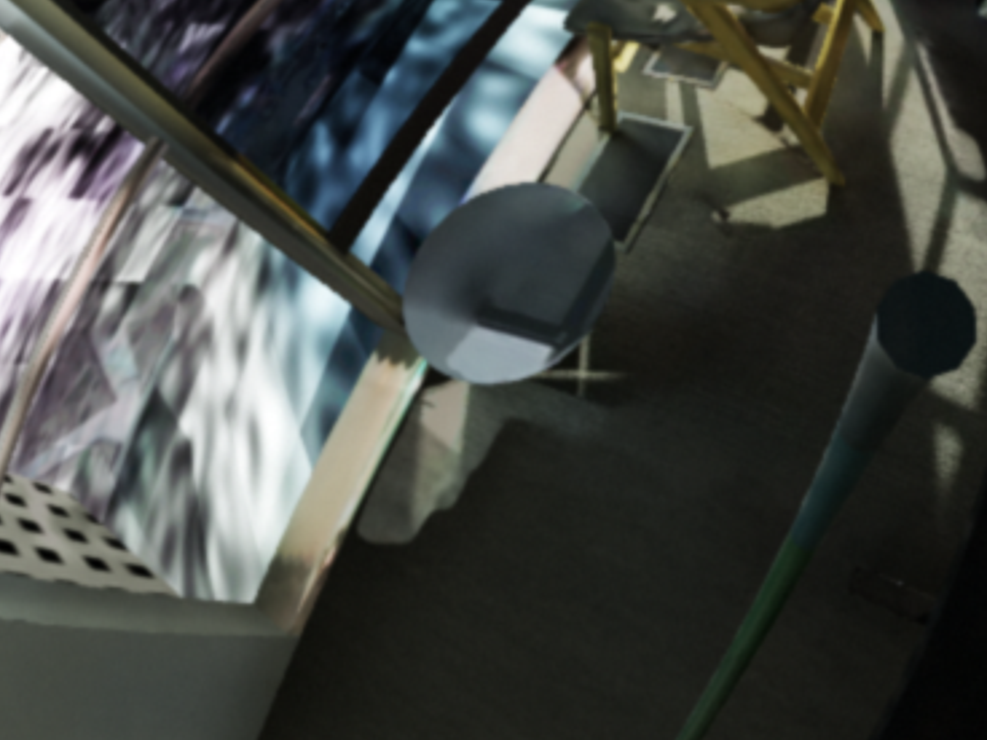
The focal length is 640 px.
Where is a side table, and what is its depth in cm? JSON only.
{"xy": [505, 312], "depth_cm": 117.6}
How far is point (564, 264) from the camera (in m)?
1.170
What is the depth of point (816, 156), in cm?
138.6
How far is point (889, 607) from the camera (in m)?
1.083
